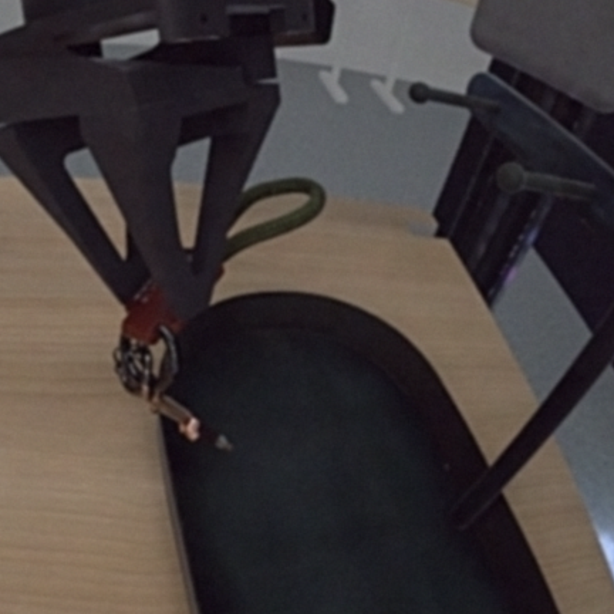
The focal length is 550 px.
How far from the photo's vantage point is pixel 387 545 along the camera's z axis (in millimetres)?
249

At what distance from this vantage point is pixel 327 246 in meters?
0.43

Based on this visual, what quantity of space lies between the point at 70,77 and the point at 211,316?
0.19m

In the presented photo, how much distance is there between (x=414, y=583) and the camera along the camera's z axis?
0.24 m

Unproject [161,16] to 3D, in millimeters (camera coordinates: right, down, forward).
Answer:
(-29, -61, 102)

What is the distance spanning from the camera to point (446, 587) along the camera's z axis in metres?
0.24

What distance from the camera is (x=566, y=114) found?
0.57m

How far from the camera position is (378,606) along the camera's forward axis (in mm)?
224

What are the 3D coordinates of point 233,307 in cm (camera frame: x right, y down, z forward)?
(-4.2, 0.0, 31.5)

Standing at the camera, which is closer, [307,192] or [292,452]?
[307,192]

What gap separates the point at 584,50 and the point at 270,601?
501mm

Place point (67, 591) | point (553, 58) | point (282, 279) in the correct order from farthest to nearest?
1. point (553, 58)
2. point (282, 279)
3. point (67, 591)

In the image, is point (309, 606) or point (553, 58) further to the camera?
point (553, 58)

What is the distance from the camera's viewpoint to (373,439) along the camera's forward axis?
296 mm

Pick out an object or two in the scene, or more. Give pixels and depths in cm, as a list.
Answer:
- keychain (148, 313): 18.3 cm

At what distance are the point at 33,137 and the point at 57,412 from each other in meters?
0.16

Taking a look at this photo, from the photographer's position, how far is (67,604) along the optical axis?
19.2 cm

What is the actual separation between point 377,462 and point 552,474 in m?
0.12
